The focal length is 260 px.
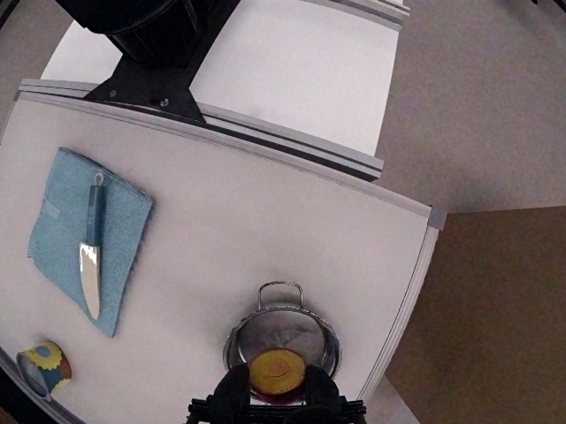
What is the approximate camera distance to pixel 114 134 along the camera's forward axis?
0.734 feet

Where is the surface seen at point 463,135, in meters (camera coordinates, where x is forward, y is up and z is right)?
(0.965, 0.357, 0.843)

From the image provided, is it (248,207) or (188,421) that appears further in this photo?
(248,207)

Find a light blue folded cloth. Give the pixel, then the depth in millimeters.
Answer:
(58, 224), 210 millimeters

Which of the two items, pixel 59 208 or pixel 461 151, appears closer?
pixel 59 208

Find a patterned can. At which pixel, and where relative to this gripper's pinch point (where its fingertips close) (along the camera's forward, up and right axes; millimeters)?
[44,359], offset (23, -63, -283)

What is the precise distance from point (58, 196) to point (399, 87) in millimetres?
1206

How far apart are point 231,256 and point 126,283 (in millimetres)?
110

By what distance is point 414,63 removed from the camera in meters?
0.980

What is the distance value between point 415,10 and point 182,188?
1.582 meters

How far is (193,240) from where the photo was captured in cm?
21.9

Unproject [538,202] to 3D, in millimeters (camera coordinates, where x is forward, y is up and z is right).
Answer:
(951, 52, 1437)

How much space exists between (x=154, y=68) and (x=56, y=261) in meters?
0.237

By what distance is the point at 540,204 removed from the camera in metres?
0.950

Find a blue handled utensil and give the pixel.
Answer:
[89, 288]

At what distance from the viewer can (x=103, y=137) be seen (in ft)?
0.734

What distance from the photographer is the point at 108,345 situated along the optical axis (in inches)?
8.45

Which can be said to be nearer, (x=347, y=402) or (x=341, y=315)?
(x=347, y=402)

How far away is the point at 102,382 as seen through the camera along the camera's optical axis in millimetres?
213

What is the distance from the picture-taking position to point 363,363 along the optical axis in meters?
0.214
